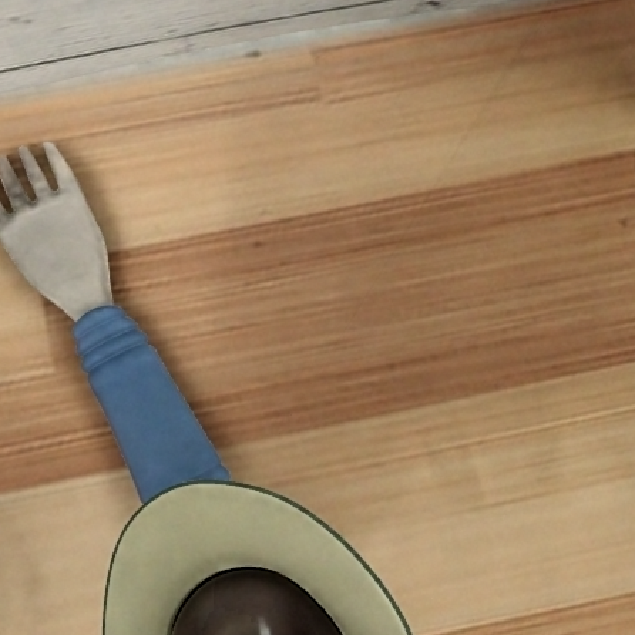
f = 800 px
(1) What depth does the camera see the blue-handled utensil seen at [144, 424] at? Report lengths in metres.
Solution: About 0.206 metres
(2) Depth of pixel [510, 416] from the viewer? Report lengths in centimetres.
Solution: About 22.4 centimetres
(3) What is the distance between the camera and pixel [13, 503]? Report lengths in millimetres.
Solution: About 212 millimetres
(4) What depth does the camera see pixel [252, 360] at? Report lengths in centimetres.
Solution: About 22.2 centimetres
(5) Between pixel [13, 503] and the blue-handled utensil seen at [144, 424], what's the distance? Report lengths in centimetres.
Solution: About 4.3 centimetres
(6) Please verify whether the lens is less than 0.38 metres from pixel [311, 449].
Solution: Yes
